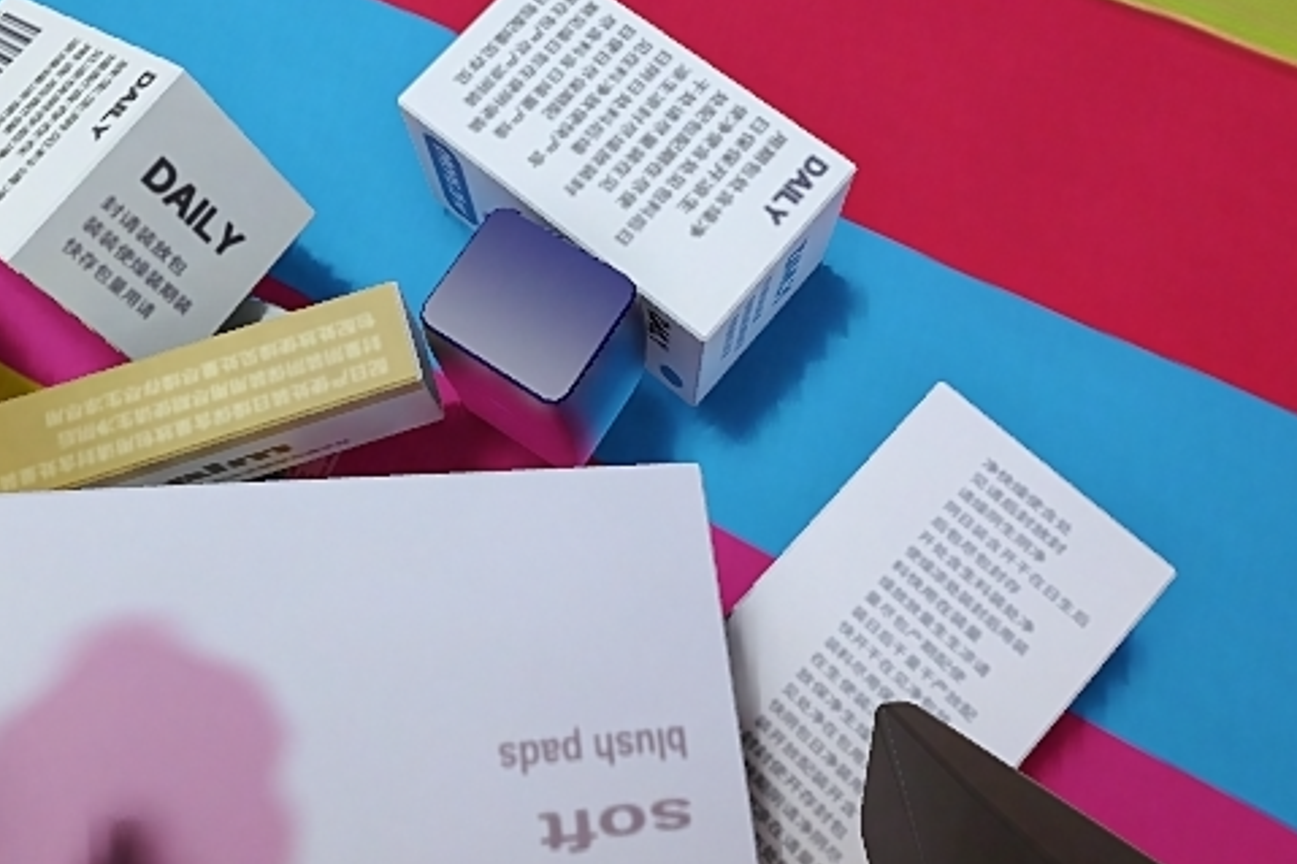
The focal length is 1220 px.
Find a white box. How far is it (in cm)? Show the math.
Location: (90, 190)
Opposite edges: (13, 267), (182, 67)
Size in the image = √((182 − 13)² + (267 − 67)²) = 262 px
Real size ≈ 4.0 cm
Depth = focal length × real size ÷ size in the image = 1220 × 4.0 ÷ 262 = 18.6 cm
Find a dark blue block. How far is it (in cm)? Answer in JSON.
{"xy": [542, 299], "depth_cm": 18.5}
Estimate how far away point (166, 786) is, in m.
0.13
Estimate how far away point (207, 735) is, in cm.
12.8
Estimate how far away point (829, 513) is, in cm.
18.1
